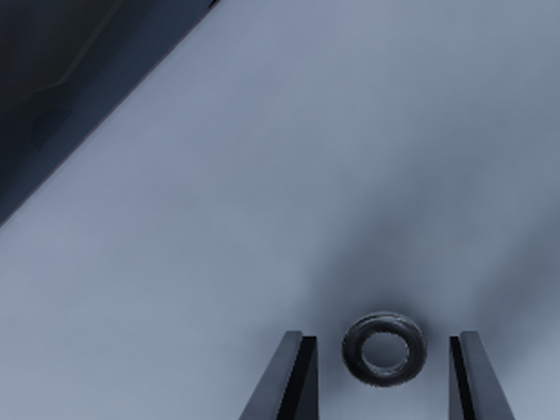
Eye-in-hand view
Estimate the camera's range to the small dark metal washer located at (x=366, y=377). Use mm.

174 mm.

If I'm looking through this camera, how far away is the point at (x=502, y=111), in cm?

14.9 cm.

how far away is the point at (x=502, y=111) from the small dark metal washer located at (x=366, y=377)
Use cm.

6.9 cm.

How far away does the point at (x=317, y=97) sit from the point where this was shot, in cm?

15.4 cm.

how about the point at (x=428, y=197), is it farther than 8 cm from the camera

Yes.

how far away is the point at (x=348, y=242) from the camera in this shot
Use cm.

16.5 cm.

